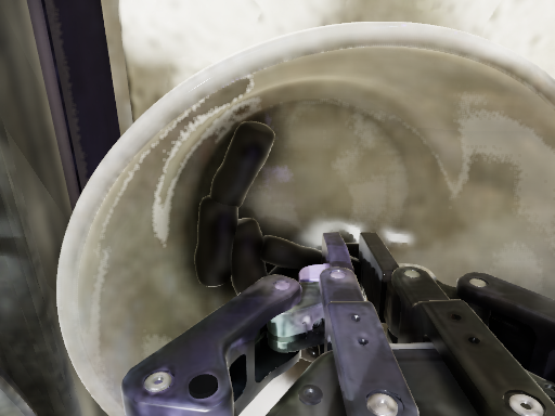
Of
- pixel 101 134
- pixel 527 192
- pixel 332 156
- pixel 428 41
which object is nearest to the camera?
pixel 428 41

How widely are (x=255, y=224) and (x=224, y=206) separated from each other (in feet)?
0.062

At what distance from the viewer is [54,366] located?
0.132 metres

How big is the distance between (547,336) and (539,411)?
0.137 feet

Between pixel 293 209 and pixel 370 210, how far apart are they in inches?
1.43

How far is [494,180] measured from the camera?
138mm

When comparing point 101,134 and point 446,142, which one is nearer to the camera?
point 446,142

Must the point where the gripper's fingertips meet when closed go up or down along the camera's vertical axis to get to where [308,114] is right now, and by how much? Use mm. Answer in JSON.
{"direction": "up", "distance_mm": 57}

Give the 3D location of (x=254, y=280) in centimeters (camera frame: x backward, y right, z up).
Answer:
(-17.3, -1.0, -3.2)

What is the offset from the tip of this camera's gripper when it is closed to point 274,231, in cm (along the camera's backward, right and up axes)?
(-1.0, -3.2, 0.9)

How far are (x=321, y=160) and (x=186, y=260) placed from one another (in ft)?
0.235

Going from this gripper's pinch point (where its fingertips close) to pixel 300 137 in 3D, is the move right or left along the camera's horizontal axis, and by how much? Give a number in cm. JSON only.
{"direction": "left", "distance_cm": 2.1}

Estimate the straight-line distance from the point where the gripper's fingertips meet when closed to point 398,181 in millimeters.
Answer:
39

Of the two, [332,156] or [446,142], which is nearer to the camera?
[446,142]

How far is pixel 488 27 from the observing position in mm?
159

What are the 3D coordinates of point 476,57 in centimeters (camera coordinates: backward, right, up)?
(-8.2, 4.2, 3.1)

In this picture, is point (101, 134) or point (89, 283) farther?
point (101, 134)

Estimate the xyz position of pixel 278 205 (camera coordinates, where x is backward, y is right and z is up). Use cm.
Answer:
(-17.6, 0.0, 0.1)

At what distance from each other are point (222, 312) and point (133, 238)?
0.042 m

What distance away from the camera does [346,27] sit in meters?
0.076

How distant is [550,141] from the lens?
107mm

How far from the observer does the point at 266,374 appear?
0.379 feet

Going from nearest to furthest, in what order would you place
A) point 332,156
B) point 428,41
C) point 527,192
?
point 428,41, point 527,192, point 332,156

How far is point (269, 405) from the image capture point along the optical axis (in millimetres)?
162

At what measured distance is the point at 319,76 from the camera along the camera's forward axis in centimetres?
12.4

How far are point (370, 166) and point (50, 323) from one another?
0.134 m

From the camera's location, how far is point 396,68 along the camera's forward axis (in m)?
0.110
